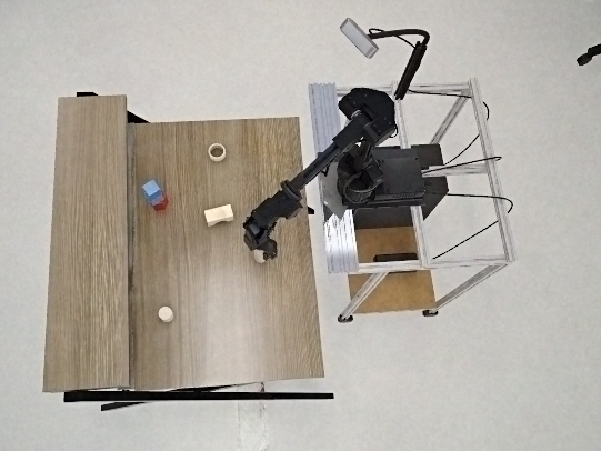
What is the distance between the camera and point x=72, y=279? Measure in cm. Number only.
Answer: 115
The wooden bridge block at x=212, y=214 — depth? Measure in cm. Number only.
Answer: 133
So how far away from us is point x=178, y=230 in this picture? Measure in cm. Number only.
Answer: 134
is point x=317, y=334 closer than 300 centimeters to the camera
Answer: yep
